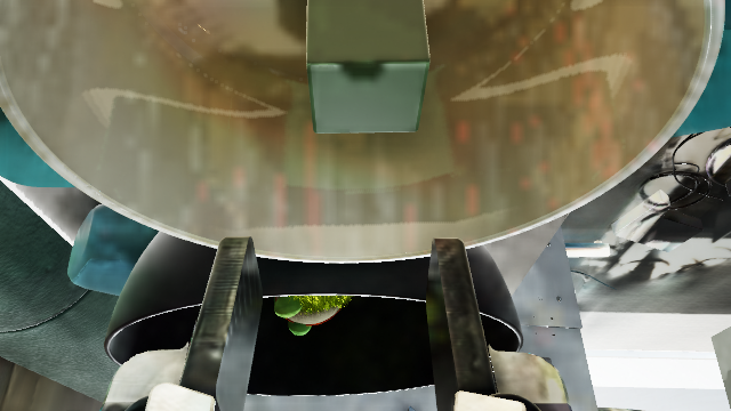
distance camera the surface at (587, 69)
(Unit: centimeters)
Looking through the camera, the surface at (587, 69) is about 13.7 centimetres away.
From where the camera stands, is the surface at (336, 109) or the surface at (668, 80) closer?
From the camera's viewpoint, the closer of the surface at (336, 109) and the surface at (668, 80) is the surface at (668, 80).
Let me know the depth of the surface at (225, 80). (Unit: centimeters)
Measured from the camera, the surface at (225, 80) is 16.9 centimetres away.
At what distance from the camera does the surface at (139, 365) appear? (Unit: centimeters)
From the lens, the surface at (139, 365) is about 9.7 centimetres away.
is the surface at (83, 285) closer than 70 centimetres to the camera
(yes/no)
yes
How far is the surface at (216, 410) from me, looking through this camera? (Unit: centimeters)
The surface at (216, 410) sits 9.4 centimetres from the camera.
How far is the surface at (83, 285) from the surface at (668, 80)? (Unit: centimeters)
A string stretched from the surface at (83, 285) to the surface at (668, 80) would measure 30.0 centimetres.
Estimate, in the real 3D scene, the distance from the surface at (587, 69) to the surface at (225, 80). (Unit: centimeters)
The real-world distance between the surface at (587, 69) and the surface at (225, 80) is approximately 10.0 centimetres.
